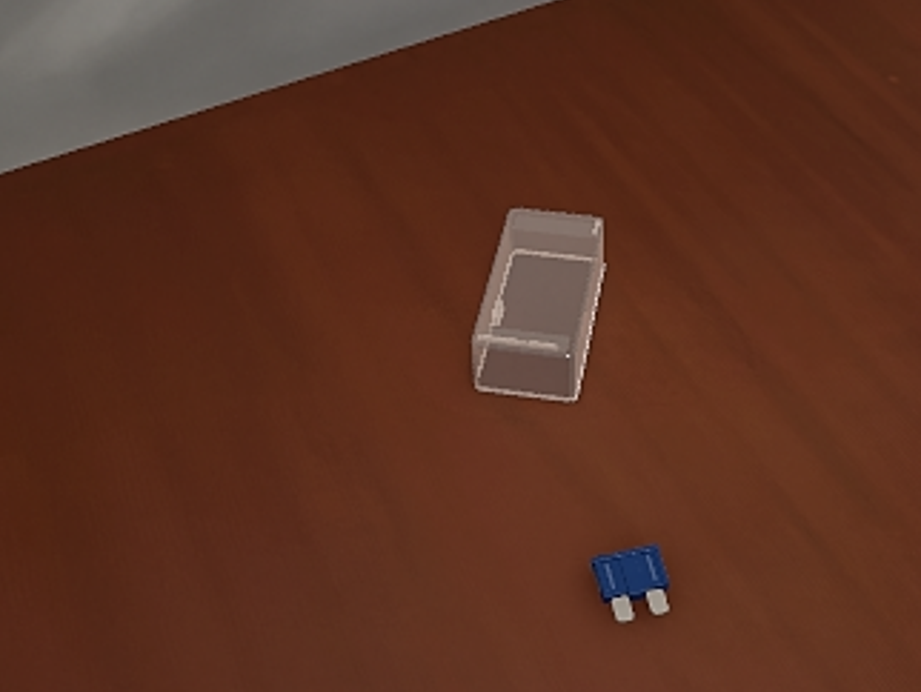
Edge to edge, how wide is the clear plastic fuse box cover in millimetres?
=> Around 34 mm across.
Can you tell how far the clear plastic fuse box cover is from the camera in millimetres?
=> The depth is 360 mm.
